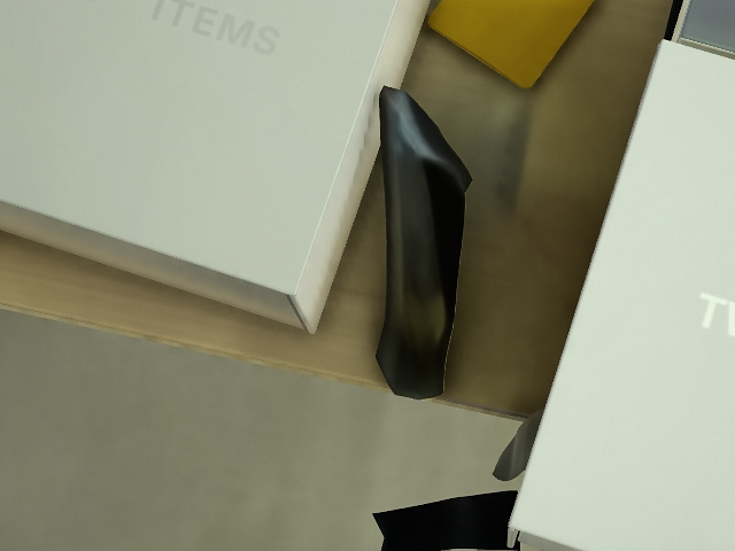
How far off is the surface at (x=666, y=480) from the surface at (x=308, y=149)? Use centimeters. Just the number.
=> 20.1
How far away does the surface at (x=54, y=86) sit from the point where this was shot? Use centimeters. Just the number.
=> 69.1
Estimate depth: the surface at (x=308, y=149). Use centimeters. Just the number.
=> 68.0
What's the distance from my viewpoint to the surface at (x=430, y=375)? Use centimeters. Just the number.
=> 75.3
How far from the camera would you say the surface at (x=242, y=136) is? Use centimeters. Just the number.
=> 68.3
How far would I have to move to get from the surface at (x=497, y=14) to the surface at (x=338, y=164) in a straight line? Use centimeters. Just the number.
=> 15.6
